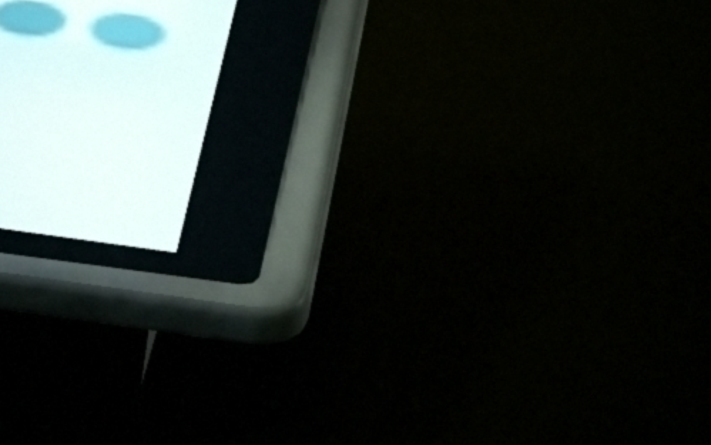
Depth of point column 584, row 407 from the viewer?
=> ~104.4 centimetres
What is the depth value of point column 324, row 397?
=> ~102.9 centimetres
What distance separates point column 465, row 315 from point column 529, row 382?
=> ~4.0 centimetres
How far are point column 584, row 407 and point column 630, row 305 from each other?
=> ~6.8 centimetres
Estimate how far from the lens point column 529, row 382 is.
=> ~105.3 centimetres
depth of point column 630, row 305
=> ~110.6 centimetres
